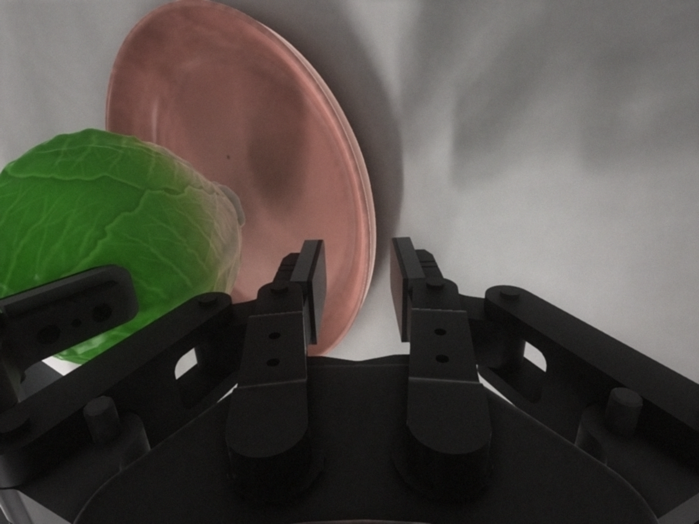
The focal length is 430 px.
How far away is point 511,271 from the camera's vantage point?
0.19 meters

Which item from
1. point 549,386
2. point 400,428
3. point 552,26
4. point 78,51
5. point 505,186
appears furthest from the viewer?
point 78,51

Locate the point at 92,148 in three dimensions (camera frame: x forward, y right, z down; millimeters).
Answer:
(164, -98, -43)

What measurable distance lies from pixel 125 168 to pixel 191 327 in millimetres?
93

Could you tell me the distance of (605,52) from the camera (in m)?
0.14

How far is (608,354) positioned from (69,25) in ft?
1.23

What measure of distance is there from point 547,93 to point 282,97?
123mm

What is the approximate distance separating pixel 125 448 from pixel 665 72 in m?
0.18

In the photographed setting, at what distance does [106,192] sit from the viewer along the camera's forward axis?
156mm

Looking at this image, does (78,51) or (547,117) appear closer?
(547,117)

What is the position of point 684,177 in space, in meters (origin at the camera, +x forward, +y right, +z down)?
(0.142, 0.110, -0.028)

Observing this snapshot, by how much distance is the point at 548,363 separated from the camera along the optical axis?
3.75 inches

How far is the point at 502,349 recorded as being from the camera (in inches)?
4.40

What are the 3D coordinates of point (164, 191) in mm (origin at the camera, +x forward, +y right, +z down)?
(169, -72, -27)

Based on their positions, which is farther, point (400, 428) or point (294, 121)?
point (294, 121)

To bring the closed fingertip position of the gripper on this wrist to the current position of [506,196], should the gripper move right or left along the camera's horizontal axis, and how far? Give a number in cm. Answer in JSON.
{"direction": "right", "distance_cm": 6.1}

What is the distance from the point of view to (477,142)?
0.574 ft

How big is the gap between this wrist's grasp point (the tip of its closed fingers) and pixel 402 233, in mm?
61

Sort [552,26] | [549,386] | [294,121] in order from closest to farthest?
1. [549,386]
2. [552,26]
3. [294,121]

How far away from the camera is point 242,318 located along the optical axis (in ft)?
0.38

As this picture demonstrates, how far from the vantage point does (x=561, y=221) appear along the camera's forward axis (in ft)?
0.55

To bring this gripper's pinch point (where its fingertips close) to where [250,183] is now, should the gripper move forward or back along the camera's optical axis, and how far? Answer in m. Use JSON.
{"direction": "forward", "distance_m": 0.096}

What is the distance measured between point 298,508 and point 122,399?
47 mm

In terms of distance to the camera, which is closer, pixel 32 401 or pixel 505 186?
pixel 32 401

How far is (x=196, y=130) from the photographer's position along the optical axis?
10.32 inches

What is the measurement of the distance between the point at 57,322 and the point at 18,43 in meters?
0.34

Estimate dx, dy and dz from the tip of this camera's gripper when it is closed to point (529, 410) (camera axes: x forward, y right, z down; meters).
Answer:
(-0.053, 0.040, 0.033)
